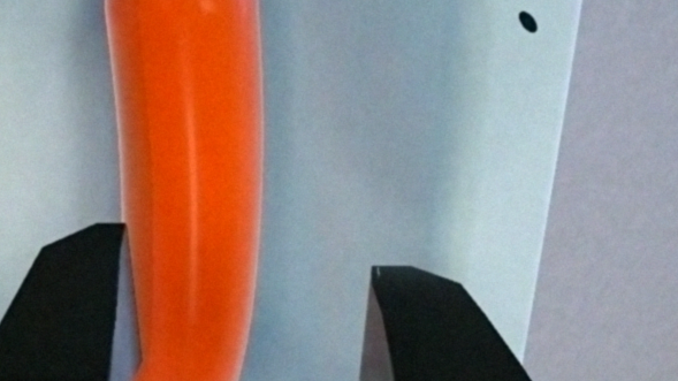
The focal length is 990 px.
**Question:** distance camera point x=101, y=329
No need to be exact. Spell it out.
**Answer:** Five inches

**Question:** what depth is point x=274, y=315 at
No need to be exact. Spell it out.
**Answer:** Nine inches

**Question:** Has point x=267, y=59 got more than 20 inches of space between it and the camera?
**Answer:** No

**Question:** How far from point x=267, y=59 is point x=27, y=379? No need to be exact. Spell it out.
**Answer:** Four inches

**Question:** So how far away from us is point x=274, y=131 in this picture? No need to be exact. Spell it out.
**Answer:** Eight inches

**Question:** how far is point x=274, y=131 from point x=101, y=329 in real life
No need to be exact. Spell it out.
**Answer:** Three inches

